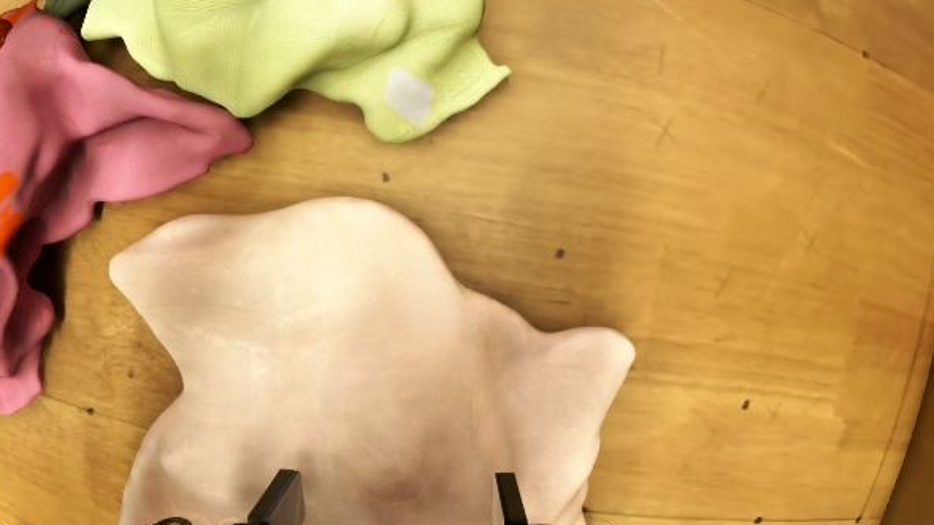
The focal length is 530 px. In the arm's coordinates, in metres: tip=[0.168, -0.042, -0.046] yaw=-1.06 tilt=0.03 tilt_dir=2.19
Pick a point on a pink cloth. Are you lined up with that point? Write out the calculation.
Pink cloth: at (15, 181)
Spot straight below the gripper: (403, 457)
Gap right in the image ≈ -0.189 m
Gap up in the image ≈ 0.125 m
Image right, in the arm's axes = (cos(yaw), sin(yaw)) = (cos(-1.06), sin(-1.06)) = (0.489, -0.872)
Image up, in the arm's axes = (-sin(yaw), cos(yaw)) = (0.872, 0.489)
Move = gap right · image right + gap up · image up = -0.189 · (0.489, -0.872) + 0.125 · (0.872, 0.489) = (0.017, 0.226) m
Target = tip + move = (0.168, -0.042) + (0.017, 0.226) = (0.185, 0.184) m
Length of the move = √(0.017² + 0.226²) = 0.227 m
Lined up (within 0.02 m)? 0.227 ≥ 0.02, so no
